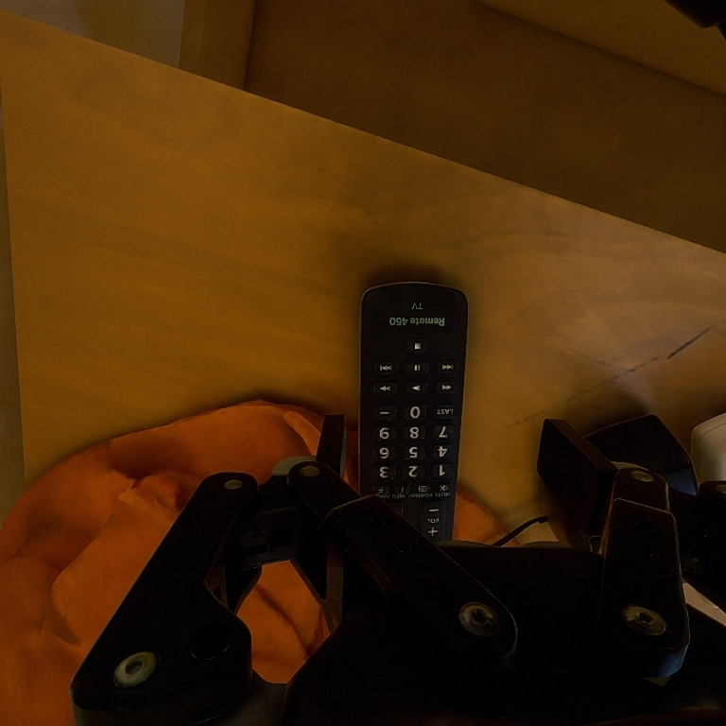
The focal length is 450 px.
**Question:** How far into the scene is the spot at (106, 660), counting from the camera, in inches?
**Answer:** ~2.5 inches

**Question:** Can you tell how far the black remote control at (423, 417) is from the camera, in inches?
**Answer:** ~8.6 inches

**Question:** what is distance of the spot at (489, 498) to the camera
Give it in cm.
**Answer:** ~27.8 centimeters

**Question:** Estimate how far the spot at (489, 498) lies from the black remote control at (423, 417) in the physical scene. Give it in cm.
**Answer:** ~9.6 centimeters

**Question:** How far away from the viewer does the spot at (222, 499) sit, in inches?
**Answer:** ~4.1 inches

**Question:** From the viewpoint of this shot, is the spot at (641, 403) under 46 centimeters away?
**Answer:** yes

